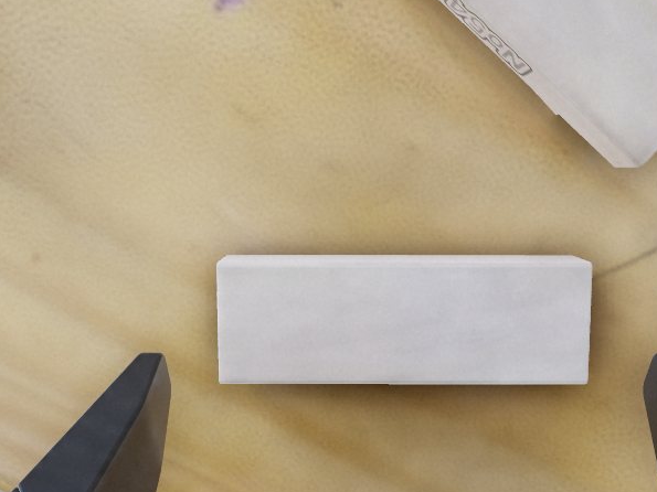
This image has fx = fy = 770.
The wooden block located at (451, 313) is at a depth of 15.4 centimeters.
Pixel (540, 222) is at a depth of 16.6 centimeters.
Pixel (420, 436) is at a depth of 17.1 centimeters.
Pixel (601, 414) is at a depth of 17.0 centimeters.
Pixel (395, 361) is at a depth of 15.5 centimeters.
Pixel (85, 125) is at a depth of 16.7 centimeters.
